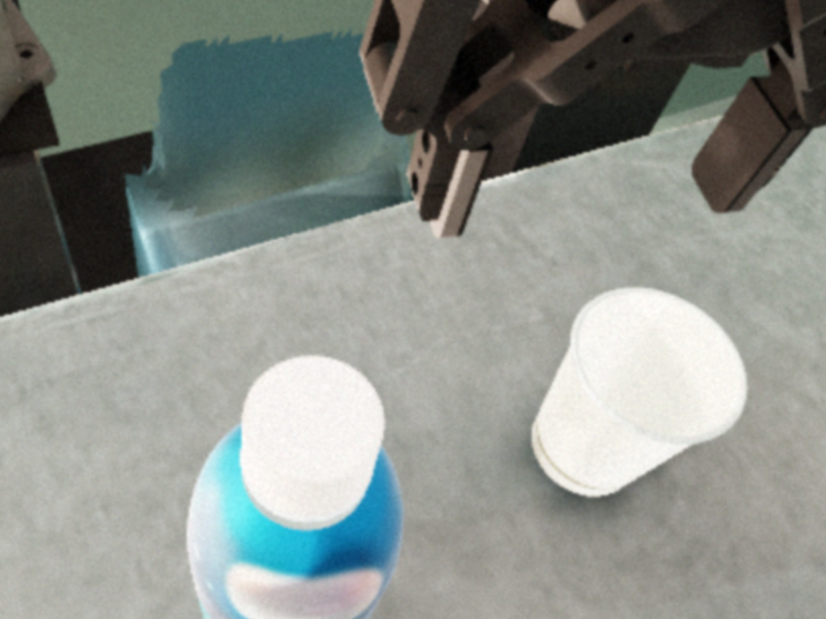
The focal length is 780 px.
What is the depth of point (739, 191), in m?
0.232
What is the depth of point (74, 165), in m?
1.177
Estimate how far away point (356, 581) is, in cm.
18.8
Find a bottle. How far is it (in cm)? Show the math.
Pixel: (301, 607)
Edges: (188, 550), (389, 582)
Apparent size = sqrt((389 - 188)^2 + (582 - 550)^2) = 204 px
Actual size ≈ 5.3 cm
Depth = focal length * actual size / apparent size = 780 * 5.3 / 204 = 20.3 cm
